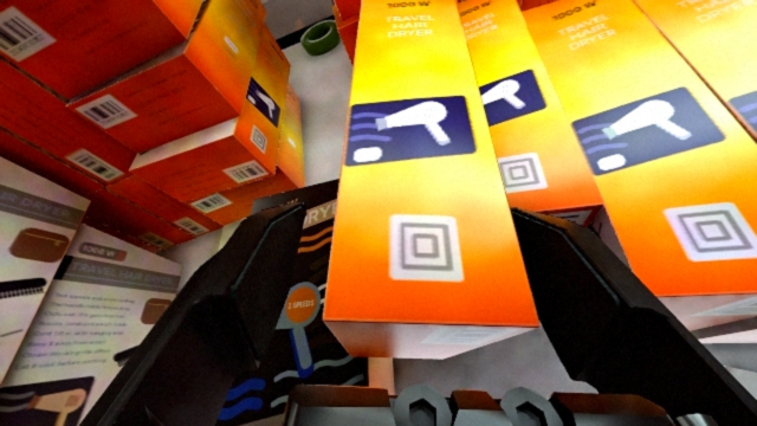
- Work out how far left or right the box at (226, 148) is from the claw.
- 5.5 in to the left.
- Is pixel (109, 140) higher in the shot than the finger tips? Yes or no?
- Yes.
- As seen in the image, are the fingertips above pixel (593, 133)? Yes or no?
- No.
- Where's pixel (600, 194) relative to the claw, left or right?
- Right.
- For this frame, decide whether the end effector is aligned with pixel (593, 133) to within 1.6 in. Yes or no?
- No.
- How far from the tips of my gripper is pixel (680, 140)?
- 4.6 in.
